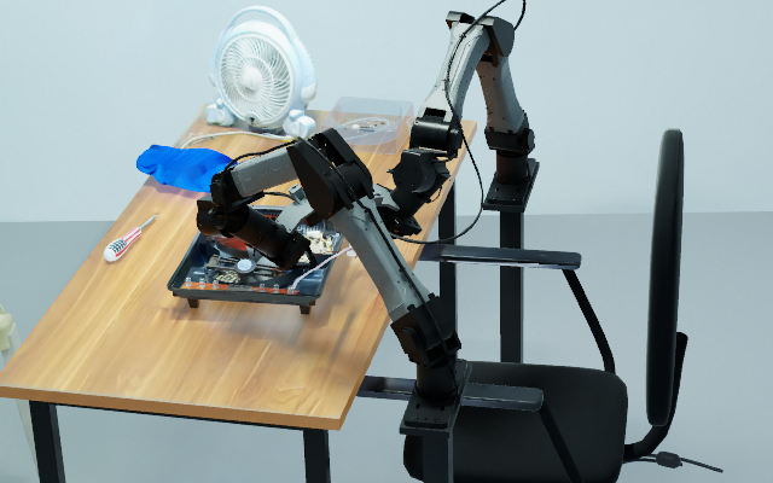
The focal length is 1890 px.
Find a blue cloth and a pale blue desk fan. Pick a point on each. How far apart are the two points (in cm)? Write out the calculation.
Blue cloth: at (166, 162), depth ≈ 377.0 cm
Pale blue desk fan: at (245, 76), depth ≈ 392.7 cm
Difference in the image plane ≈ 23.7 cm
Depth difference = 392.7 − 377.0 = 15.7 cm
Straight-line distance = √(difference in the image plane² + depth difference²) = √(23.7² + 15.7²) = 28.4 cm
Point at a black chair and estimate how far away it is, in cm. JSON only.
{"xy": [552, 408], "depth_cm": 350.1}
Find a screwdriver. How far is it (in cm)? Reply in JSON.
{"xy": [109, 254], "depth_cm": 346.0}
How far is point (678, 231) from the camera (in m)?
3.103
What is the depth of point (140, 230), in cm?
355.8
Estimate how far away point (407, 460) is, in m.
3.402
